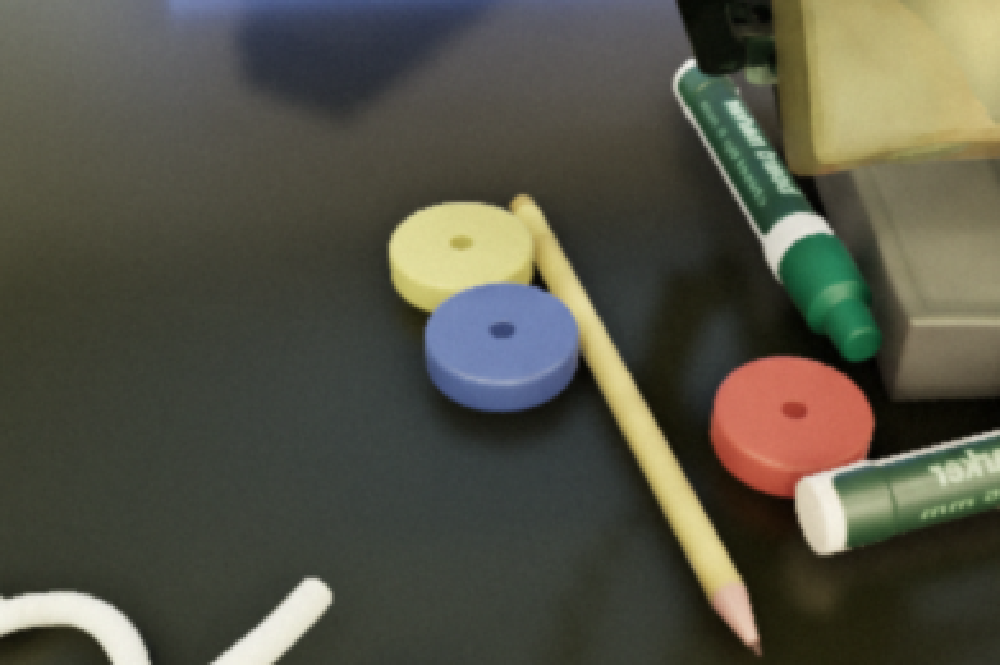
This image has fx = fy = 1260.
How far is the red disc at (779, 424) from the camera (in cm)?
30.5
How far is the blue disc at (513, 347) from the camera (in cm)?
29.6
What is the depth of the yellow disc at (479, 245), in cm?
32.8
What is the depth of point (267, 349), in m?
0.307
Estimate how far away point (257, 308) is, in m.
0.318
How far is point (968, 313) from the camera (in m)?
0.294
